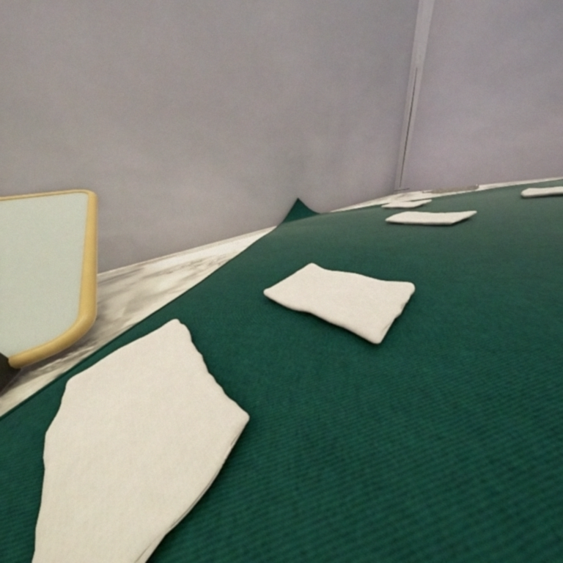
Compute the depth of the white gauze at x=371, y=321 in camera coordinates. Tell me briefly. In this image, the depth of the white gauze at x=371, y=321 is roughly 68 mm.
Which is farther away in this picture, point x=56, y=187 or point x=286, y=433? Tell me briefly. Comparing how far point x=56, y=187 and point x=286, y=433 are from the camera, the farther is point x=56, y=187.
distance from camera to point x=146, y=158? Tell me briefly. Point x=146, y=158 sits 253 mm from the camera.
Say which is nearer to the lens: point x=56, y=545 or point x=221, y=343. Tell me briefly. Looking at point x=56, y=545 and point x=221, y=343, what sits nearer the lens is point x=56, y=545.
How far back from the lens is point x=541, y=316? Tell me briefly. Along the camera's viewing axis, point x=541, y=316 is 65 mm out.
how far away is point x=152, y=205 from the camera in this shot
Tell me briefly. Relative to the camera, point x=152, y=205 sits at a depth of 274 mm.
Tell me how far it is between point x=146, y=158 and the white gauze at x=371, y=321. Tell me briefly. Measured in 3D, the distance from point x=146, y=158 to the white gauze at x=371, y=321 is 372 mm.
distance from point x=221, y=343 to point x=541, y=316? Tell me briefly. The distance of point x=221, y=343 from point x=541, y=316 is about 135 mm.
